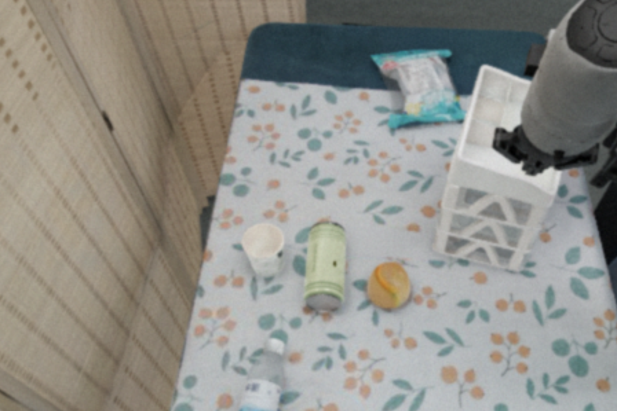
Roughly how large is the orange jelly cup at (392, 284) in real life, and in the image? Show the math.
Physical size ≈ 8.4 cm
Endpoints: (371, 305), (406, 271)
Size in the image = √((406 − 371)² + (305 − 271)²) = 49 px
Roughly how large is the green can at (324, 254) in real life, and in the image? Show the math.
Physical size ≈ 15.5 cm
Endpoints: (323, 311), (326, 221)
Size in the image = √((326 − 323)² + (311 − 221)²) = 90 px
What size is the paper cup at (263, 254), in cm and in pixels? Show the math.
Physical size ≈ 8.9 cm
Endpoints: (263, 224), (263, 276)
Size in the image = 276 − 224 = 52 px
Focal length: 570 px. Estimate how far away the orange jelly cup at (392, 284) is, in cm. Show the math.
Distance from the camera = focal length × physical size ÷ size in the image = 570 × 8.4 ÷ 49 = 97.7 cm
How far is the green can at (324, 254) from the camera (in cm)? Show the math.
Distance from the camera = focal length × physical size ÷ size in the image = 570 × 15.5 ÷ 90 = 98.2 cm
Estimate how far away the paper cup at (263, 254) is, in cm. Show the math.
Distance from the camera = focal length × physical size ÷ size in the image = 570 × 8.9 ÷ 52 = 97.6 cm
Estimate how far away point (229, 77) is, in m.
1.607
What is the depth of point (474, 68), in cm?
129.2
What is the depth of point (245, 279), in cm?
98.8
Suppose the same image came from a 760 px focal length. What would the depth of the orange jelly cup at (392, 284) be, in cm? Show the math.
Distance from the camera = focal length × physical size ÷ size in the image = 760 × 8.4 ÷ 49 = 130.3 cm
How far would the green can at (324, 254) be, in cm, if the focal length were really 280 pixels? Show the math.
Distance from the camera = focal length × physical size ÷ size in the image = 280 × 15.5 ÷ 90 = 48.2 cm
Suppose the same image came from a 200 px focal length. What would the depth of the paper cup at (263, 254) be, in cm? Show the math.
Distance from the camera = focal length × physical size ÷ size in the image = 200 × 8.9 ÷ 52 = 34.2 cm
